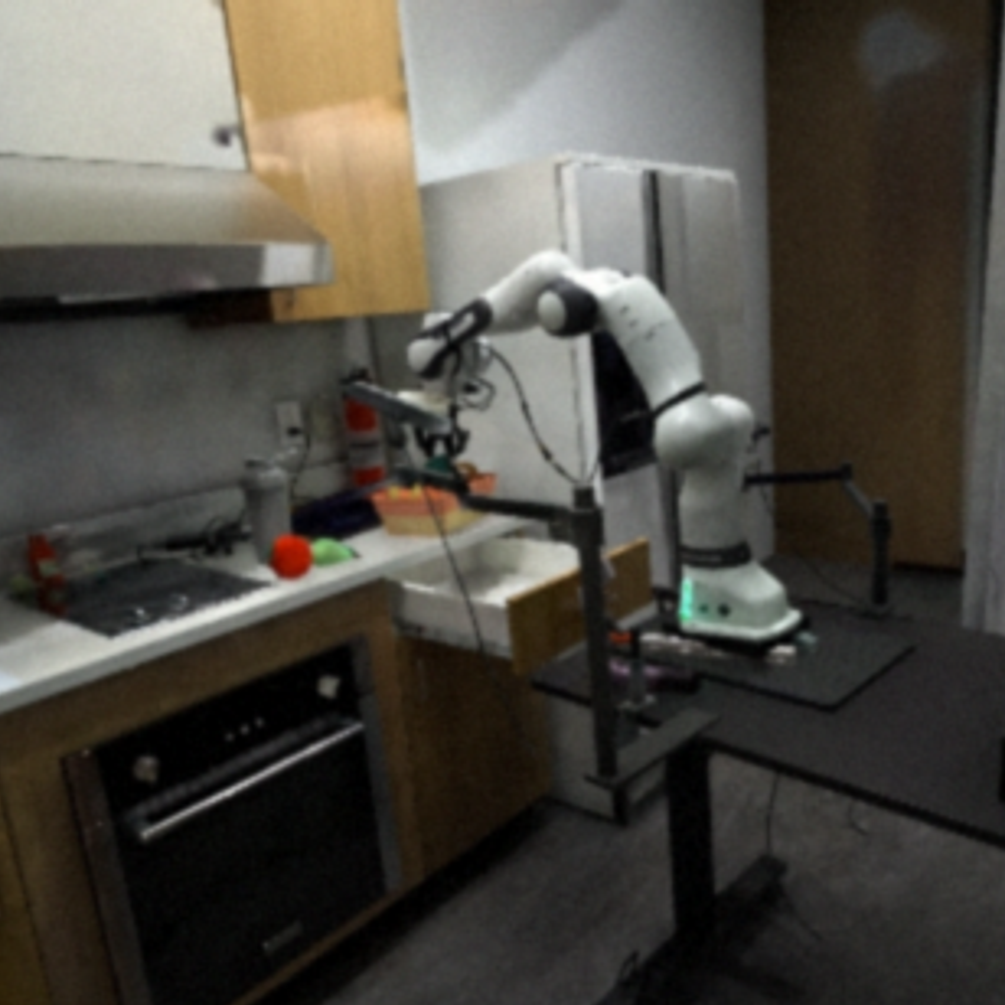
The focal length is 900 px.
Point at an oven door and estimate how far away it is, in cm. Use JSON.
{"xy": [265, 869], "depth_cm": 169.9}
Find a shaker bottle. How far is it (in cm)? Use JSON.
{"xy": [259, 504], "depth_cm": 185.6}
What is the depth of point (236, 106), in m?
1.813
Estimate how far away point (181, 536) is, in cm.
211.1
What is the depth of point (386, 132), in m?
2.108
